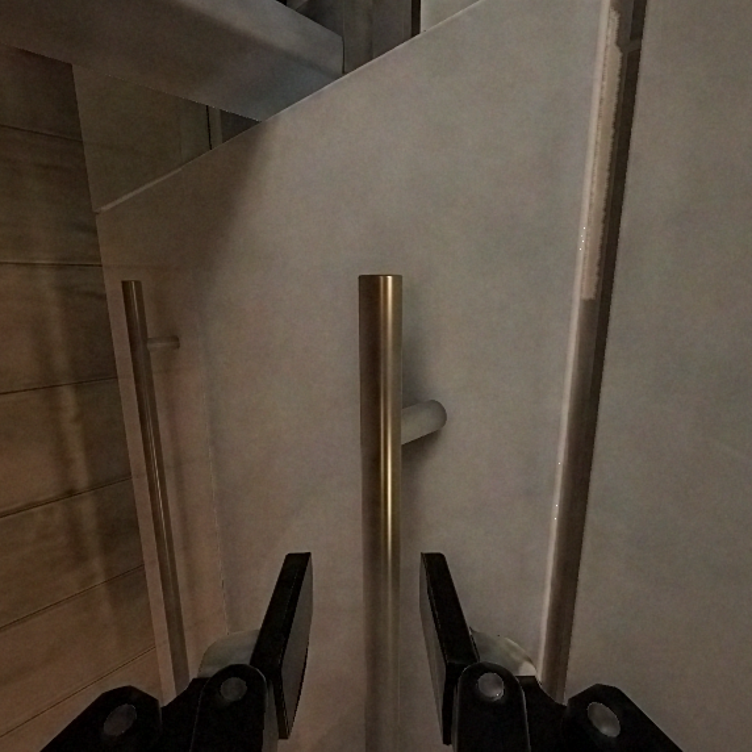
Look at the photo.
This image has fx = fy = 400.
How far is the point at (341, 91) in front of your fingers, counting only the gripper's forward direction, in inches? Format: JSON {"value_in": 2.2}
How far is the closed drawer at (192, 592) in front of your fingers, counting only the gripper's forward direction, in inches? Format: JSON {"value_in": 8.4}
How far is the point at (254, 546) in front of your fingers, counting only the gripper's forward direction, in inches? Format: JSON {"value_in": 4.8}
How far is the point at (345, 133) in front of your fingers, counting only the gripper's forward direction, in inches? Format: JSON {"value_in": 2.1}
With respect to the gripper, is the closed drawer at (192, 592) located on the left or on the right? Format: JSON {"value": "left"}
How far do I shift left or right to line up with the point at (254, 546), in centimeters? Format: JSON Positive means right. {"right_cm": -7.3}
